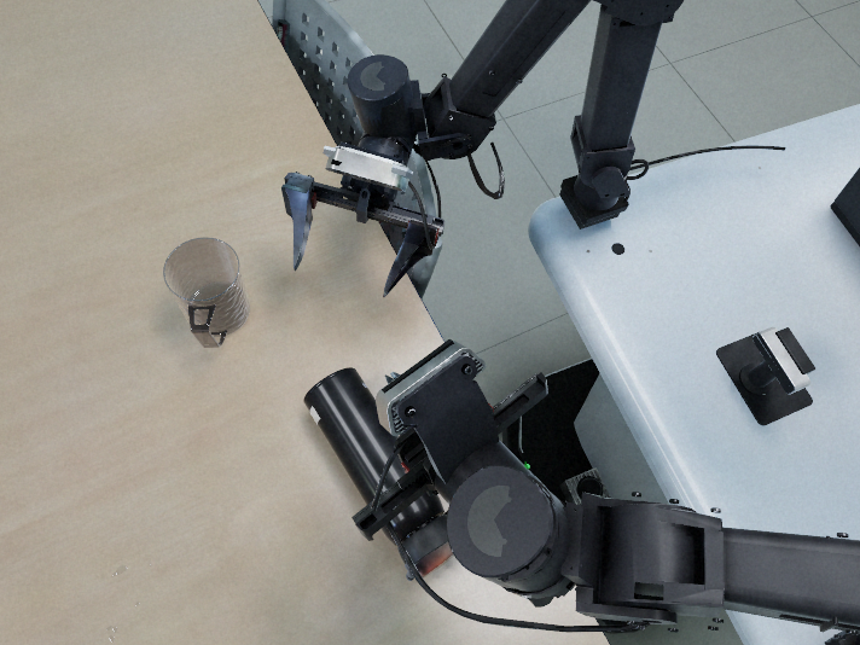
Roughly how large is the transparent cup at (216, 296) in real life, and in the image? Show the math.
Actual size: about 11.8 cm
Edge pixels: (186, 241), (235, 332)
Apparent size = sqrt((235 - 186)^2 + (332 - 241)^2) = 103 px
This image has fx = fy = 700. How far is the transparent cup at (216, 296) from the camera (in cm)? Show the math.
Distance = focal length * actual size / apparent size = 700 * 11.8 / 103 = 80.2 cm
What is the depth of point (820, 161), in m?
1.090
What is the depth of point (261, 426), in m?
0.768
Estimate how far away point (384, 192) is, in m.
0.720
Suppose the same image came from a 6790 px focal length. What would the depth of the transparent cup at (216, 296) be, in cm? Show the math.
Distance = focal length * actual size / apparent size = 6790 * 11.8 / 103 = 777.9 cm
